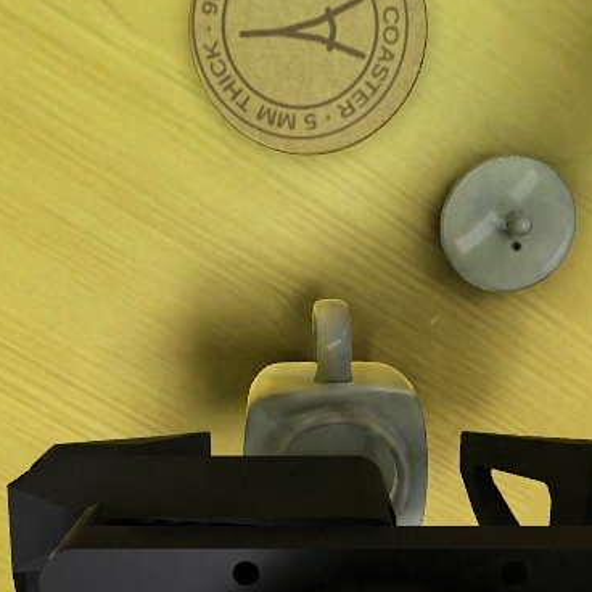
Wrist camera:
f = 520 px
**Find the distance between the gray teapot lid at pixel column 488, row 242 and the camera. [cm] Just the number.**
20.8

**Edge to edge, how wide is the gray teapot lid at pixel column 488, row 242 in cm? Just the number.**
5.5

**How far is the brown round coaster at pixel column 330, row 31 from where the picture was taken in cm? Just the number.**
20.5

